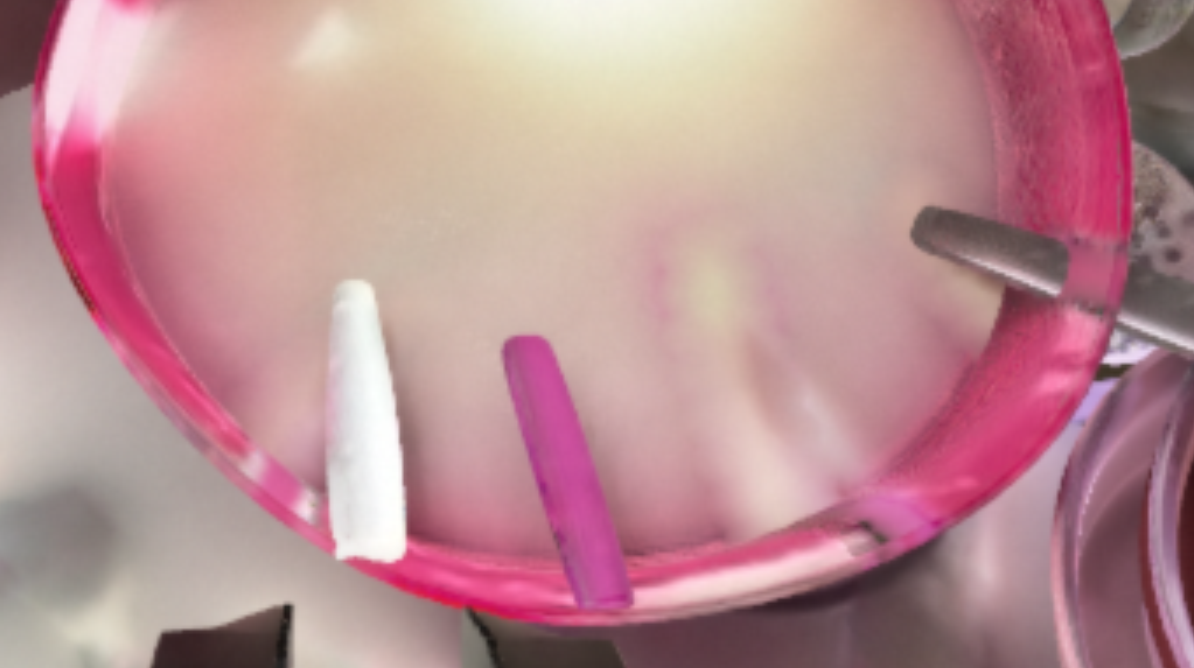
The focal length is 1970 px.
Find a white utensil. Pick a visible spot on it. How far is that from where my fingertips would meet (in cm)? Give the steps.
Where the fingertips would meet: at (377, 632), depth ≈ 23.5 cm
White utensil: at (351, 459), depth ≈ 33.1 cm
Ahead = object depth - fingertip depth = 33.1 - 23.5 = 9.6 cm
Right of the fingertips ≈ -0.1 cm
Down from the fingertips ≈ -0.2 cm
Straight-line distance = √(ahead² + right² + down²) = √(9.6² + (-0.1)² + (-0.2)²) = 9.6 cm
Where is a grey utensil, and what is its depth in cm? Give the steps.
Location: (947, 239)
Opposite edges: (913, 223), (1067, 274)
Span in the image = √((1067 - 913)² + (274 - 223)²) = 162 px
Physical span ≈ 2.9 cm
Depth = focal length · physical span / span in the image = 1970 · 2.9 / 162 = 35.3 cm
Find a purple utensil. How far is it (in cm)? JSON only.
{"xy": [572, 522], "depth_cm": 32.5}
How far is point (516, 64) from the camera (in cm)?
38.2
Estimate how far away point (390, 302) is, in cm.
35.9
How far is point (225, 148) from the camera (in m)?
0.375
